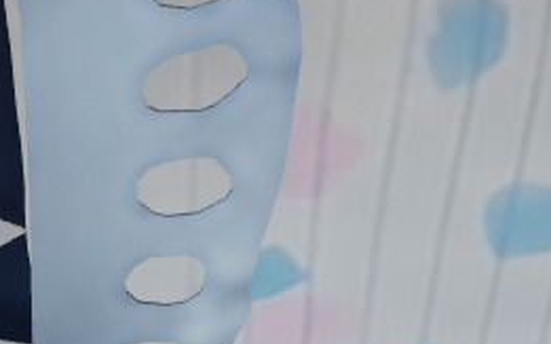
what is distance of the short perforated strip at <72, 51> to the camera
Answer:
8.8 cm
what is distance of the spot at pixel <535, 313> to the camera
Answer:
19.3 cm
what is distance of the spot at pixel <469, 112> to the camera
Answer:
16.8 cm
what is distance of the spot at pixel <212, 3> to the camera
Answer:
8.7 cm
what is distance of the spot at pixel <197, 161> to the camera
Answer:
16.7 cm
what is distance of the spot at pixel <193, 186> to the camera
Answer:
17.0 cm
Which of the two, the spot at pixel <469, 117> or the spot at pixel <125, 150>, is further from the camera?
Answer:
The spot at pixel <469, 117>
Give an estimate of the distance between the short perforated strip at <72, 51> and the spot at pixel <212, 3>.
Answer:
0.9 cm
